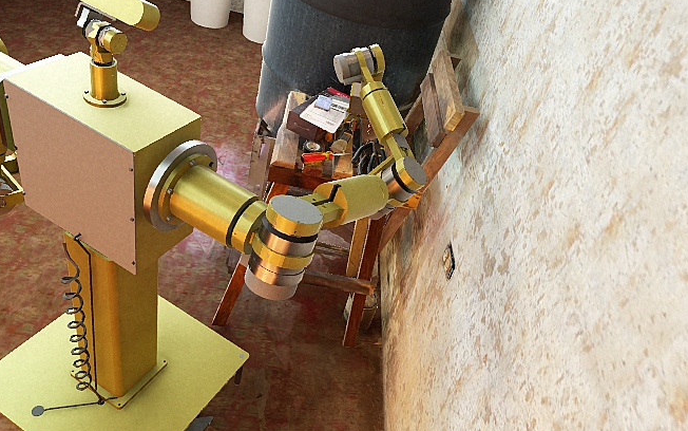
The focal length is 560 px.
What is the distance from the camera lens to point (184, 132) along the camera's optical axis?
99.9 cm

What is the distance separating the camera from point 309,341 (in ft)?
6.836

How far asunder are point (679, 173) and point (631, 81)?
0.214 meters

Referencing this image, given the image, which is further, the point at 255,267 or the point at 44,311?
the point at 44,311

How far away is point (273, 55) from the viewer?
1941 millimetres

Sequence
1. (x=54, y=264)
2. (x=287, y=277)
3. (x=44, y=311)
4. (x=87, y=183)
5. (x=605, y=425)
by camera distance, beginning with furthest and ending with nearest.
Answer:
(x=54, y=264) > (x=44, y=311) > (x=87, y=183) > (x=287, y=277) > (x=605, y=425)

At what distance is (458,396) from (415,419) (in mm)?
319

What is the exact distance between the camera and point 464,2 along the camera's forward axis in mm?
1961

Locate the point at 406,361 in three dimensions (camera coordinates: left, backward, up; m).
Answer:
(-0.198, -1.783, -0.460)

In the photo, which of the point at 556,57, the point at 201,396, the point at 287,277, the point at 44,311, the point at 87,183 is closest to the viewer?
the point at 287,277

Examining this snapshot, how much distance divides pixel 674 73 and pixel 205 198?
0.739 meters

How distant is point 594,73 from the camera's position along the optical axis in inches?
39.44

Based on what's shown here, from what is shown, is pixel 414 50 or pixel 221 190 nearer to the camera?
pixel 221 190

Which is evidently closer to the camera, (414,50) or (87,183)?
(87,183)

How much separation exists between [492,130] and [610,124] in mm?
530

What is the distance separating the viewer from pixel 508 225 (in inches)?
48.54

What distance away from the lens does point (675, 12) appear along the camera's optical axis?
31.89 inches

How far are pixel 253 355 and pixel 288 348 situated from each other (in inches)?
5.08

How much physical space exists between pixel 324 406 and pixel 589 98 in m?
1.335

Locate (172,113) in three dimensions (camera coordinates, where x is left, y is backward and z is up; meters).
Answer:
(0.306, -1.008, 0.182)

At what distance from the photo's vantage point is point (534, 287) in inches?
41.77

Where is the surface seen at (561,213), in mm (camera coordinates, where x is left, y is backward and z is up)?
(-396, -1019, 3)

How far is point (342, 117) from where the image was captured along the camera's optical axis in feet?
5.449
